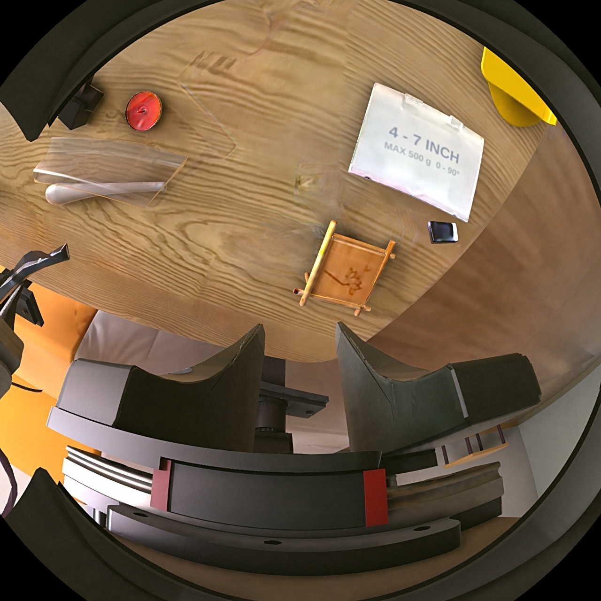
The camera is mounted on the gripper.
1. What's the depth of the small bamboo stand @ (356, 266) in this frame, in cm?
24.0 centimeters.
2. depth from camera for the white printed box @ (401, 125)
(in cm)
13.8 centimeters.
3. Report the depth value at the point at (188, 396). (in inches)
2.2 inches.
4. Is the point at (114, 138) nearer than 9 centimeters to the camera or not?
No.
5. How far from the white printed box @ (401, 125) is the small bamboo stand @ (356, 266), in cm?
13.6 centimeters.
